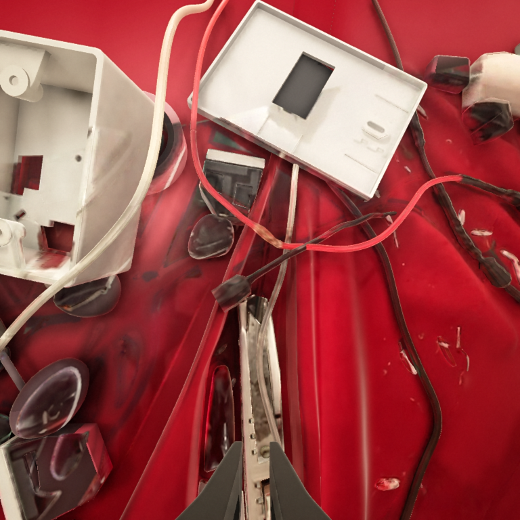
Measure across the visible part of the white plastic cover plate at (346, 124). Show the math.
Real size ≈ 12.8 cm
Edges: (218, 54), (398, 143)
Apparent size = √((398 − 218)² + (143 − 54)²) = 201 px
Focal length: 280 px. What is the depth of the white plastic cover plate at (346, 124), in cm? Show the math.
Depth = focal length × real size ÷ apparent size = 280 × 12.8 ÷ 201 = 17.8 cm
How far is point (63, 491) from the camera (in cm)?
13.9
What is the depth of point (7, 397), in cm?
15.7
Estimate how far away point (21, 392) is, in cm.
14.2
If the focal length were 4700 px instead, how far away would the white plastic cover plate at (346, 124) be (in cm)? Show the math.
Depth = focal length × real size ÷ apparent size = 4700 × 12.8 ÷ 201 = 299.3 cm
